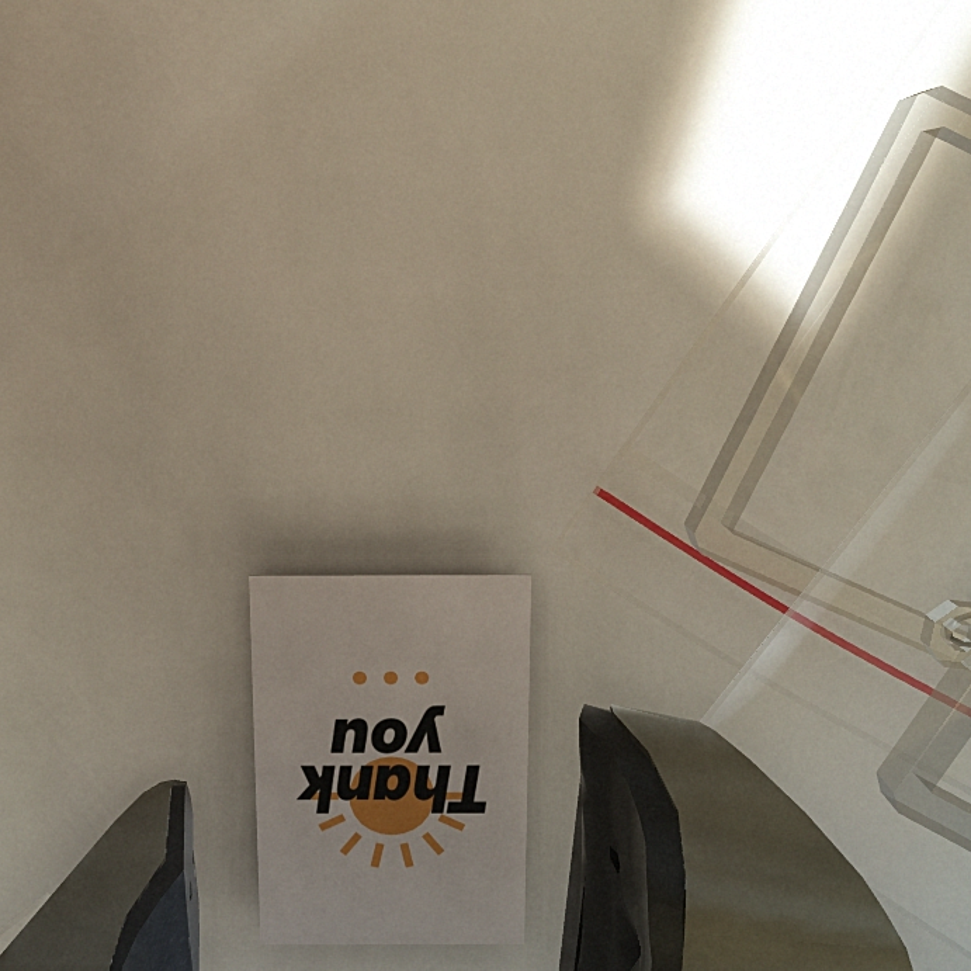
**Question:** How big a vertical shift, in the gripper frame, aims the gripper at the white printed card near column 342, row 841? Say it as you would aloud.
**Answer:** Thirteen millimetres down

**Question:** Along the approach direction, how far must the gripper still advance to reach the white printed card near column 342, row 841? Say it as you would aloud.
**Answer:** Nine millimetres

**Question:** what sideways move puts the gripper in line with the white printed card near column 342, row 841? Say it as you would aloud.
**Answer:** Five millimetres to the left

